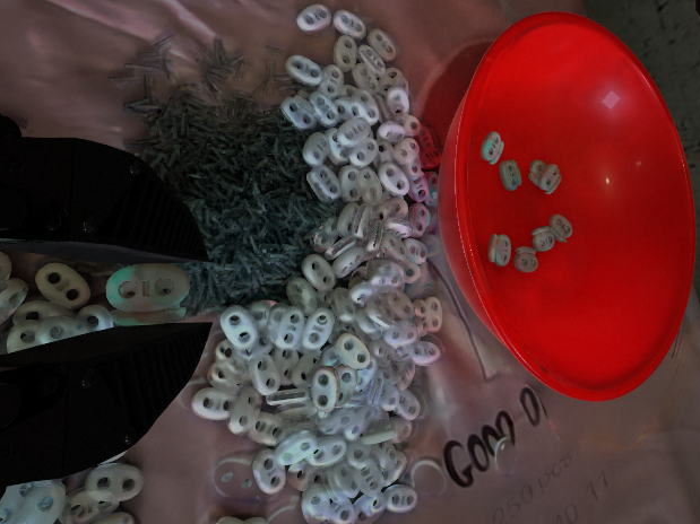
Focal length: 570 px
Input: lateral offset of the red plastic bowl near (632, 209) from the gripper fingers? Report lengths in cm. Round it. Return JSON. Count right as positive.
Output: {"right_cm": 22}
Input: After going 15 centimeters forward, am I still short of the red plastic bowl near (632, 209)? Return JSON.
Output: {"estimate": true}
Input: vertical distance from gripper axis to the red plastic bowl near (632, 209) (tool frame)? Report lengths in cm. Round it. Return JSON. Use signs: + is down.
Output: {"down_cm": -6}
